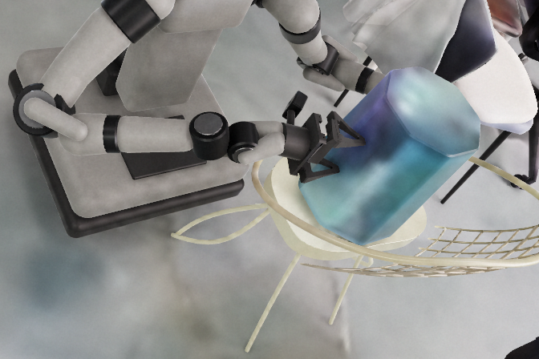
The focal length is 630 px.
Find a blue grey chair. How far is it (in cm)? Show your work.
Pixel: (480, 46)
Endpoints: (456, 27), (498, 45)
Size in the image = √((498 - 456)² + (45 - 27)²) = 46 px
Real size ≈ 9.8 cm
Depth = focal length × real size / size in the image = 630 × 9.8 / 46 = 134.2 cm
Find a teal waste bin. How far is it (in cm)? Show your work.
Pixel: (399, 155)
Endpoints: (320, 224), (457, 87)
Size in the image = √((457 - 320)² + (224 - 87)²) = 194 px
Real size ≈ 35.2 cm
Depth = focal length × real size / size in the image = 630 × 35.2 / 194 = 114.3 cm
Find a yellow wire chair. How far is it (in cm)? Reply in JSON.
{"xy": [308, 228], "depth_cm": 98.7}
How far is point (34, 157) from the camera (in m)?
1.615
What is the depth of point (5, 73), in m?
1.729
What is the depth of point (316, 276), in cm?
172.4
